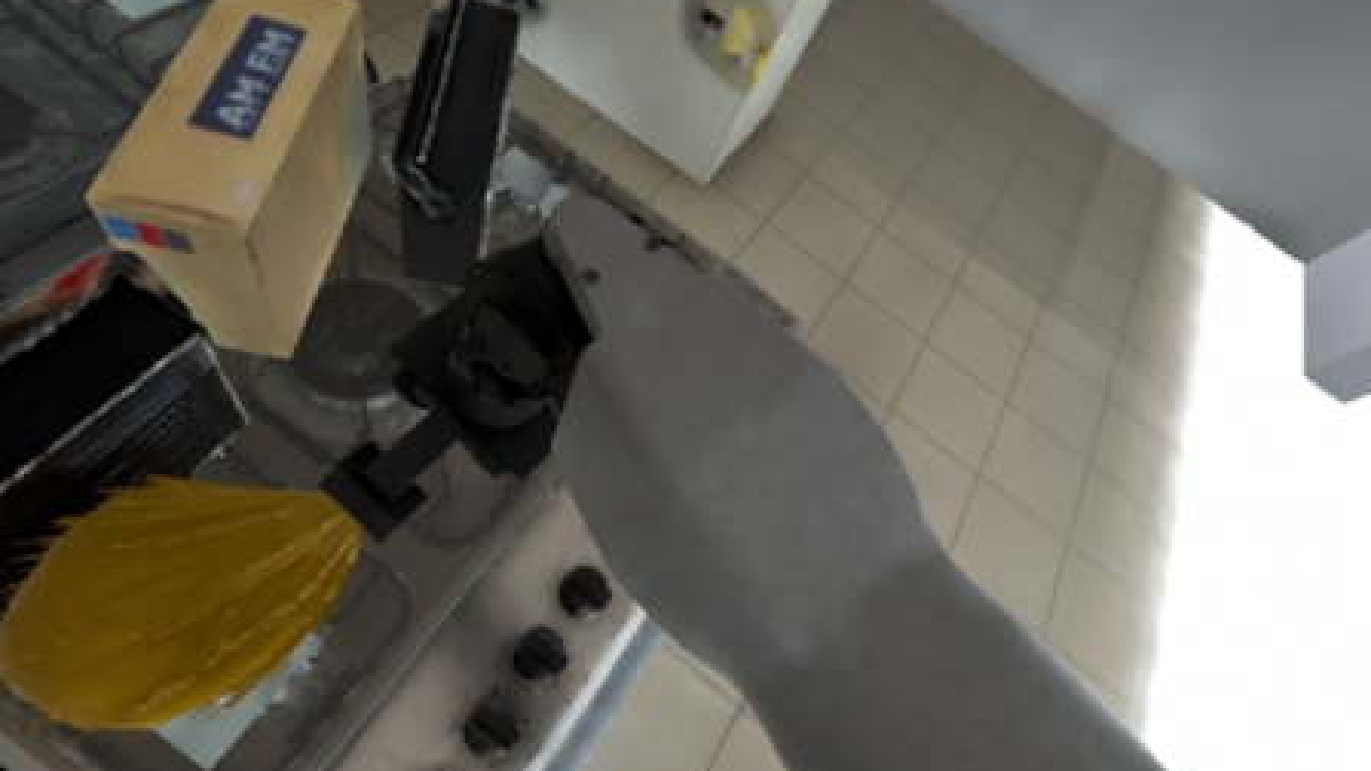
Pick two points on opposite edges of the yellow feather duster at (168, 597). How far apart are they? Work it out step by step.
True size ≈ 13.4 cm
Opposite edges: (97, 507), (246, 694)
Size in pixels = √((246 - 97)² + (694 - 507)²) = 239 px
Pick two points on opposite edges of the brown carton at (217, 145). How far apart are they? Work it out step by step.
True size ≈ 18.2 cm
Opposite edges: (138, 114), (351, 199)
Size in pixels = √((351 - 138)² + (199 - 114)²) = 229 px
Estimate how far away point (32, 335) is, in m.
0.370
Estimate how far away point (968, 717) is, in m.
0.202
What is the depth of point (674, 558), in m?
0.227
